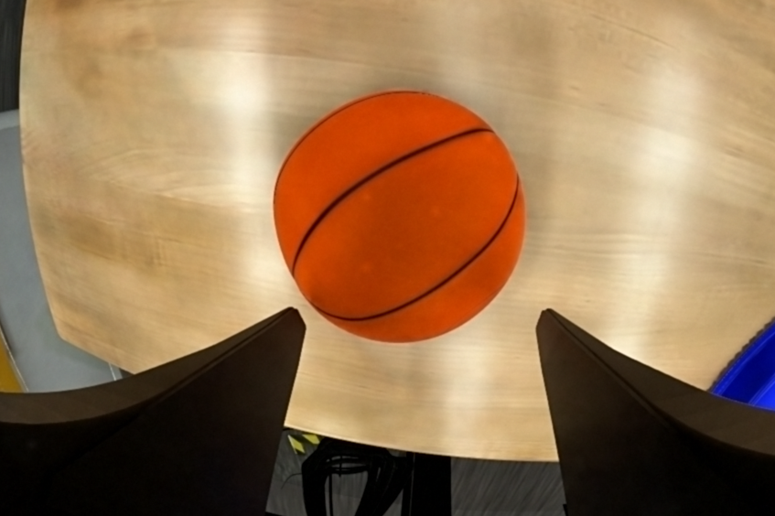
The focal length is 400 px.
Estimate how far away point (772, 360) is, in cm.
20.5
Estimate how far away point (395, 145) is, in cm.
10.5
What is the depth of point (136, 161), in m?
0.178
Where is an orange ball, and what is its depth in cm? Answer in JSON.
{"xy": [411, 170], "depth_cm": 10.2}
